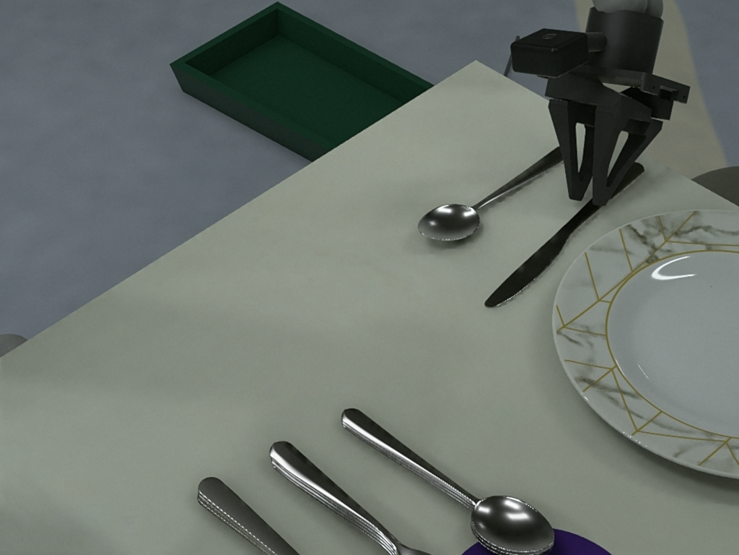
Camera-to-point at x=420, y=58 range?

It's roughly 2.46 m from the lens.

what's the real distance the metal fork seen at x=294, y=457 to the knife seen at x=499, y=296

Roughly 0.21 m in a straight line.

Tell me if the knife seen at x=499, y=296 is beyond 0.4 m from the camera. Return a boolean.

True

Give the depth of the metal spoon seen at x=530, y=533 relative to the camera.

About 0.83 m from the camera.

